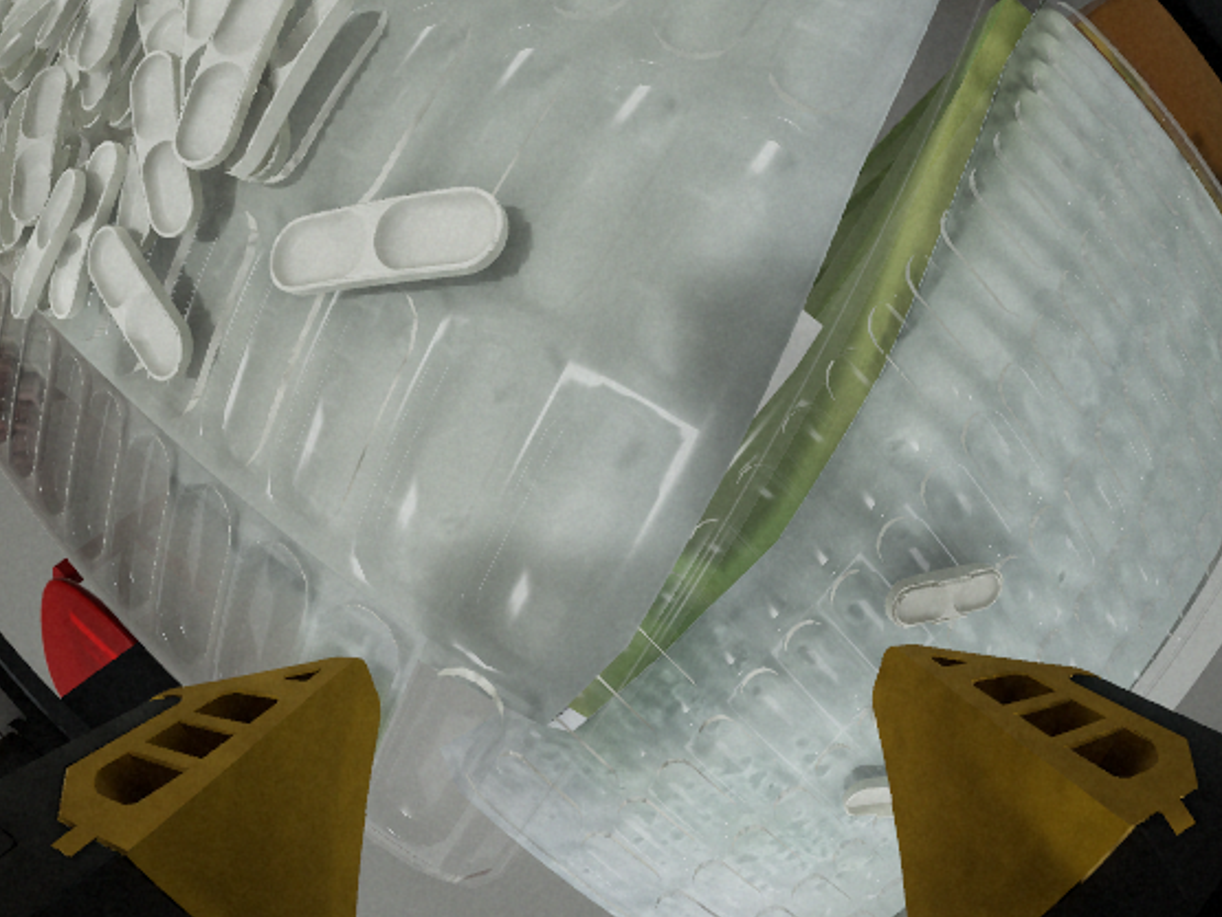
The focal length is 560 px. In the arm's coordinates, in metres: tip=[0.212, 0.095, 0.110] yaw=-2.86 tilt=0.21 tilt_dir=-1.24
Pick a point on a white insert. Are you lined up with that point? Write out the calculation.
White insert: pixel (464, 240)
Spot straight below the gripper: (626, 605)
Error right in the picture: about -0.034 m
Error up in the picture: about 0.082 m
Picture right, in the arm's axes = (cos(yaw), sin(yaw)) = (cos(-2.86), sin(-2.86)) = (-0.961, -0.278)
Picture up, in the arm's axes = (-sin(yaw), cos(yaw)) = (0.278, -0.961)
Move = error right * picture right + error up * picture up = -0.034 * (-0.961, -0.278) + 0.082 * (0.278, -0.961) = (0.055, -0.069) m
Target = tip + move = (0.212, 0.095) + (0.055, -0.069) = (0.267, 0.026) m
Distance to move = sqrt(0.055^2 + (-0.069)^2) = 0.088 m
Lined up (within 0.02 m)? 0.088 >= 0.02, so no
